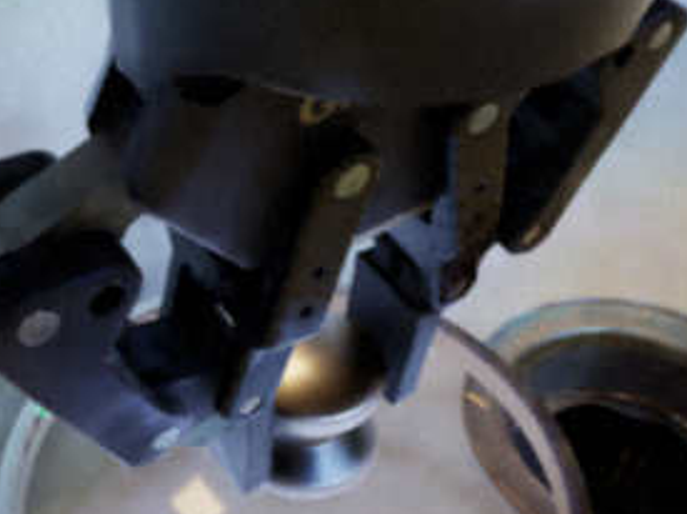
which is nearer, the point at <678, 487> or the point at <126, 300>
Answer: The point at <126, 300>.
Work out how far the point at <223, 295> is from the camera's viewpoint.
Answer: About 159 millimetres.
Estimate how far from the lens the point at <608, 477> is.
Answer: About 357 millimetres.
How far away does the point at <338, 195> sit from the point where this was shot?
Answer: About 134 millimetres.
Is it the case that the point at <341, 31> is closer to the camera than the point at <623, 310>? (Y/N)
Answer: Y.
